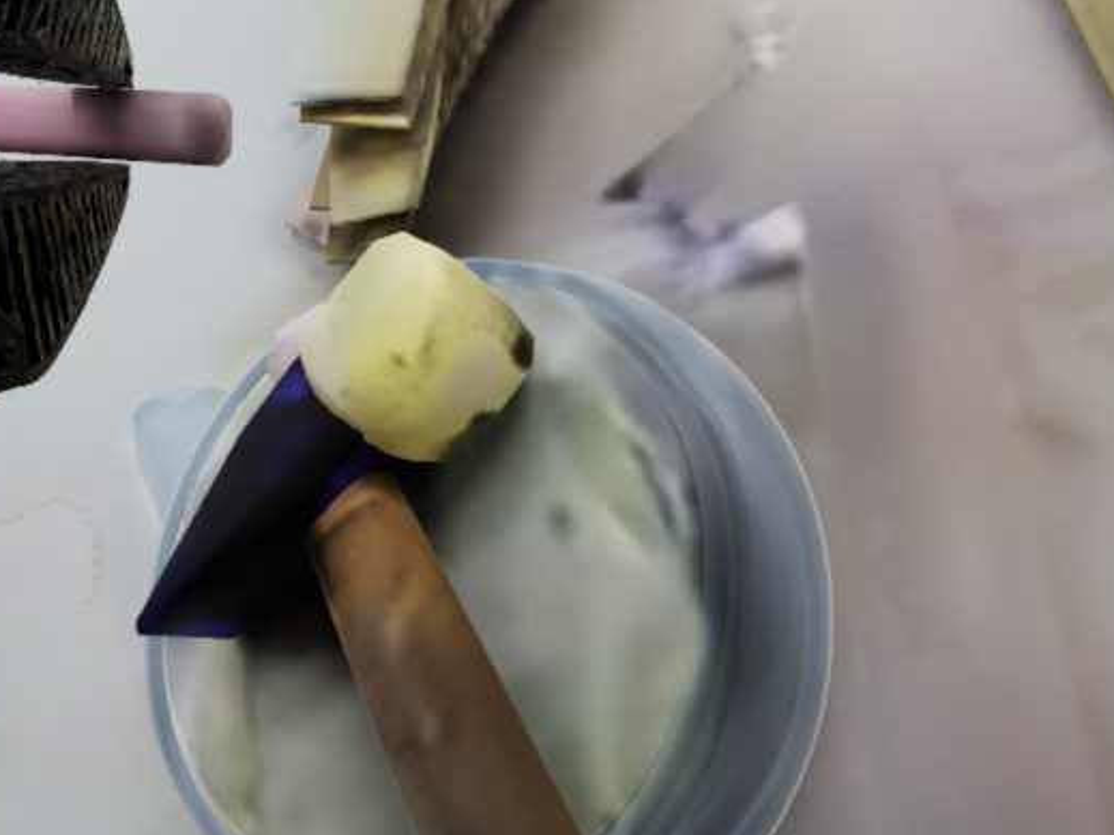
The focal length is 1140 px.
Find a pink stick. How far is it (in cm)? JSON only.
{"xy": [80, 123], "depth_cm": 19.2}
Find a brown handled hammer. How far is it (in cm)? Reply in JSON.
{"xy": [479, 825], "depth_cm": 17.9}
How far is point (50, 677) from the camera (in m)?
0.313
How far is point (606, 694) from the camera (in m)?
0.198
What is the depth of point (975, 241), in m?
0.247
